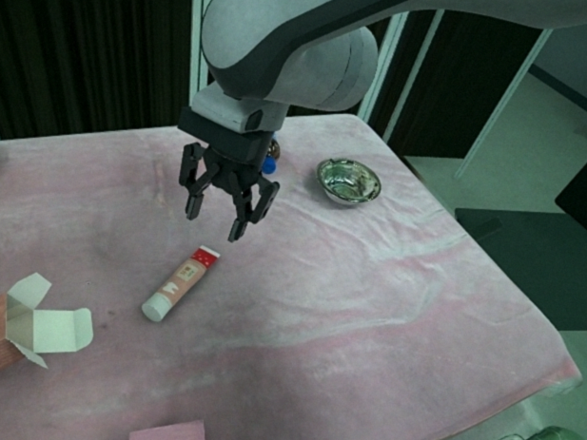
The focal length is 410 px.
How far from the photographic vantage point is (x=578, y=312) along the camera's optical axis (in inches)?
45.30

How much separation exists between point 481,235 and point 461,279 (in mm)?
600

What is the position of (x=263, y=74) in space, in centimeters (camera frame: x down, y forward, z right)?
(-11.6, 32.7, -2.4)

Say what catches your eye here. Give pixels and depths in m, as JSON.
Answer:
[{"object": "toothpaste box", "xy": [28, 334], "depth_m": 0.370}, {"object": "silver metal bowl", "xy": [342, 171], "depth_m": 0.844}]

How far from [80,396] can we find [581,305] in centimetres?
126.9

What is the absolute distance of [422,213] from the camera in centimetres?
83.2

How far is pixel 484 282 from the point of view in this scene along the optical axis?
2.398ft

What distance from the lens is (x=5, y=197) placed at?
0.65 meters

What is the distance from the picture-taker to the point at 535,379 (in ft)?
2.01

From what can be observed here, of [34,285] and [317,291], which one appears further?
[317,291]

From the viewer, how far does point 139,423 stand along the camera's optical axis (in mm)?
464

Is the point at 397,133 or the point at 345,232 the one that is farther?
the point at 397,133

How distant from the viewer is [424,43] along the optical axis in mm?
1729

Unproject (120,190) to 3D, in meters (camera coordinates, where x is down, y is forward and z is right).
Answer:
(-0.051, 0.707, -0.298)

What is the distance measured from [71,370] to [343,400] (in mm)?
335

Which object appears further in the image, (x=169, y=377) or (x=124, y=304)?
(x=124, y=304)

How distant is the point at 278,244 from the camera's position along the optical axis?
2.278 ft

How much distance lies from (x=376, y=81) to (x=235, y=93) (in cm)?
109.1
